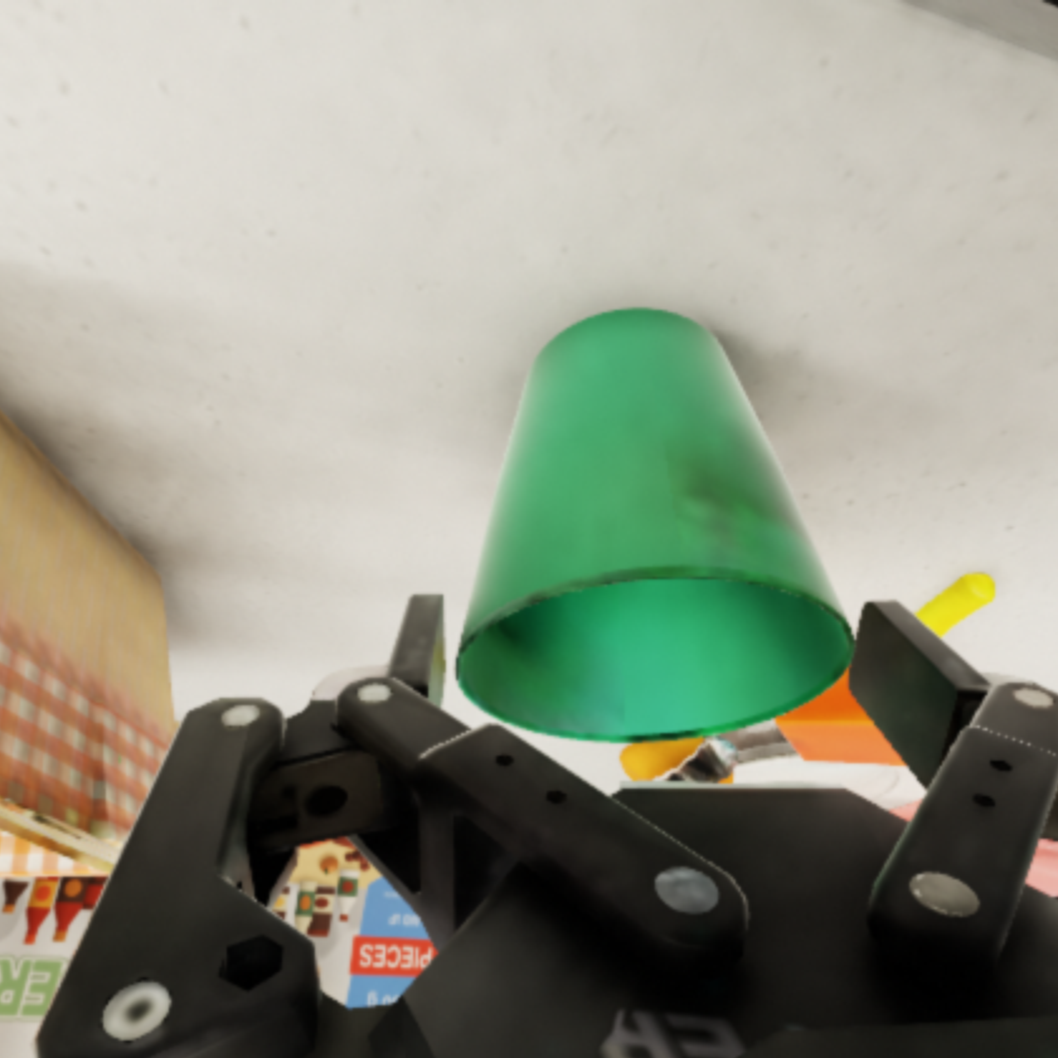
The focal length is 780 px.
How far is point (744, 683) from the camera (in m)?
0.185
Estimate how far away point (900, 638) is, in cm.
14.4
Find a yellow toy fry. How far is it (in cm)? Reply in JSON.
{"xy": [955, 603], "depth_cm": 28.1}
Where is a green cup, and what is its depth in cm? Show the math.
Position in the image: (706, 625)
Endpoints: (530, 367), (690, 737)
Size in the image = sqrt((690 - 530)**2 + (737 - 367)**2) = 403 px
Real size ~ 9.6 cm
Depth = focal length * real size / size in the image = 780 * 9.6 / 403 = 18.6 cm
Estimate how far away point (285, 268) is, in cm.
16.8
